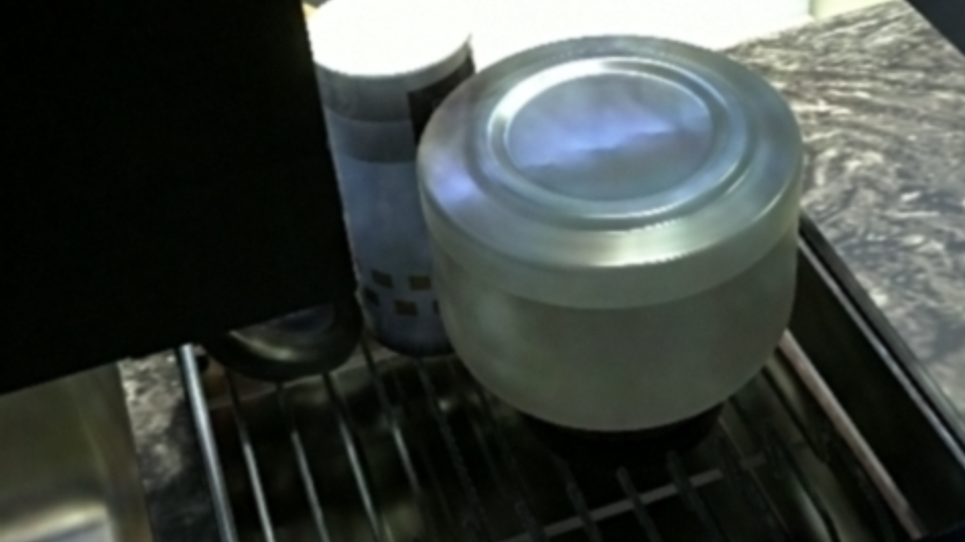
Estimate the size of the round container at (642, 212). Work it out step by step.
Actual span ≈ 20.2 cm
Edge pixels: (610, 34), (610, 472)
Span in the image = 472 − 34 = 438 px
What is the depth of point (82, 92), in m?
0.233
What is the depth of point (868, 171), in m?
0.965
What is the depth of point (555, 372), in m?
0.606
